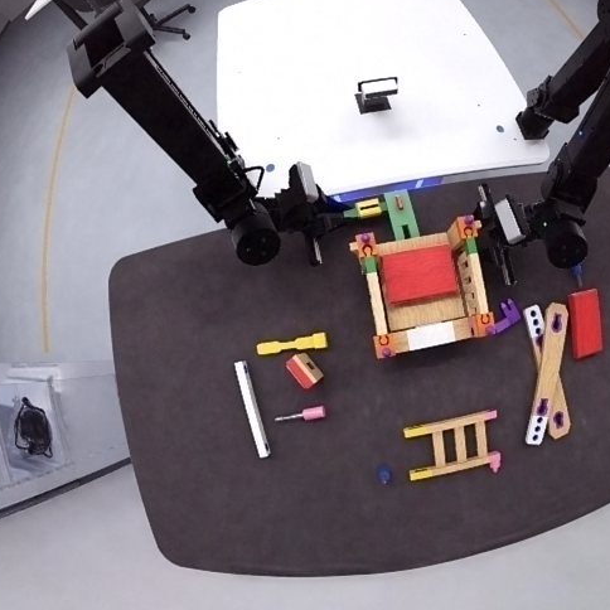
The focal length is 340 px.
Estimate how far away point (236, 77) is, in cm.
66.7
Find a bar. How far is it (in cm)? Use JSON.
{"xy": [258, 432], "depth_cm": 53.6}
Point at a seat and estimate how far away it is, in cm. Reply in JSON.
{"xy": [425, 264], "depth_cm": 48.0}
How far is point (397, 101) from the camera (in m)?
0.60
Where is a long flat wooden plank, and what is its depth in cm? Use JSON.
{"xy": [548, 379], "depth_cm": 48.0}
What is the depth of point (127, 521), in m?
0.75
